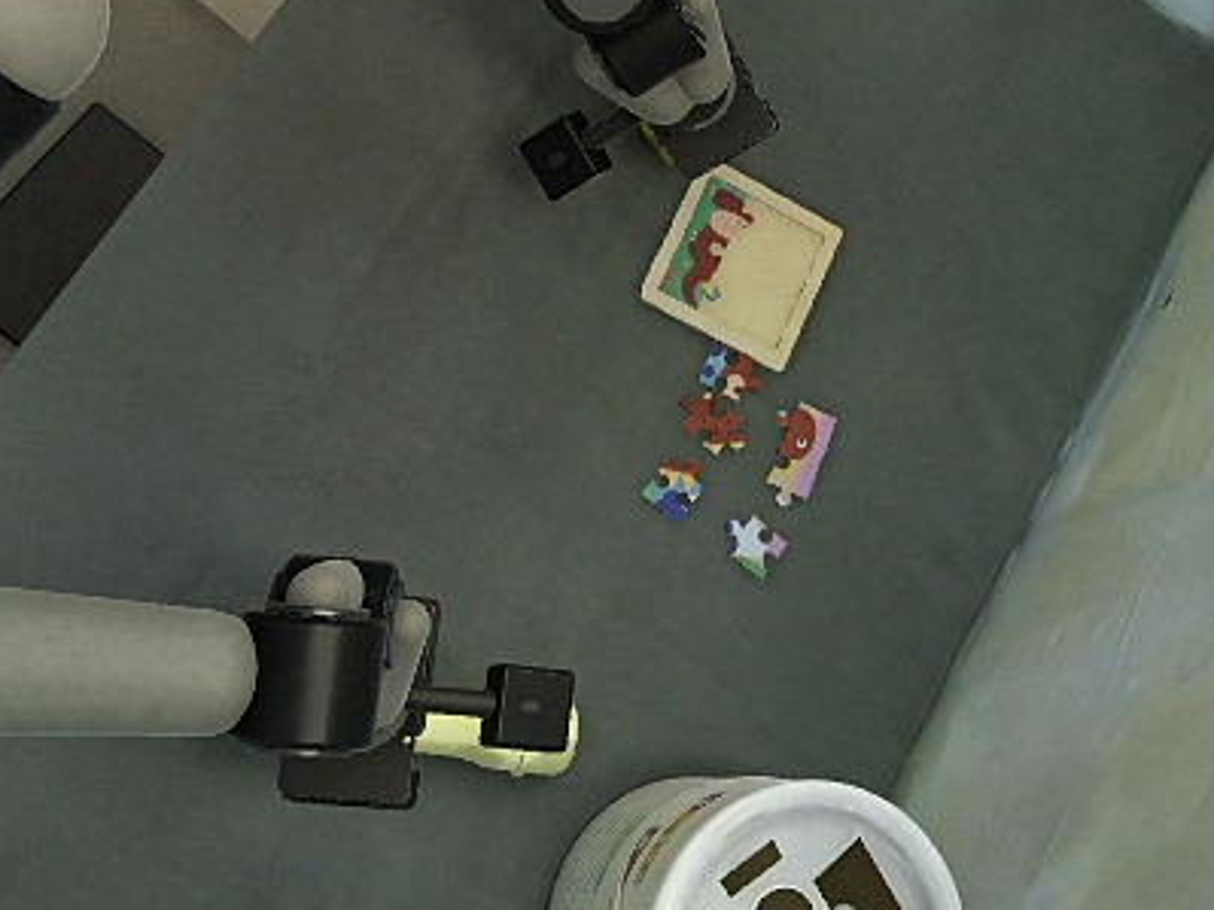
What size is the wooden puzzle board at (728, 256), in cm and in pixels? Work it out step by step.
True size ~ 11.0 cm
Opposite edges: (669, 225), (812, 301)
Apparent size = sqrt((812 - 669)**2 + (301 - 225)**2) = 162 px
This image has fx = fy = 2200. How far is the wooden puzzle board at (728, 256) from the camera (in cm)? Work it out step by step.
Distance = focal length * true size / apparent size = 2200 * 11.0 / 162 = 149.4 cm
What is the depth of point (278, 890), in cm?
126.2
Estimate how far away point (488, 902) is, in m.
1.308
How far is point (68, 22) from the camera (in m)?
0.839
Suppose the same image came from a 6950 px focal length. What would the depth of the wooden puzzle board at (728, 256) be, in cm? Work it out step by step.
Distance = focal length * true size / apparent size = 6950 * 11.0 / 162 = 471.9 cm
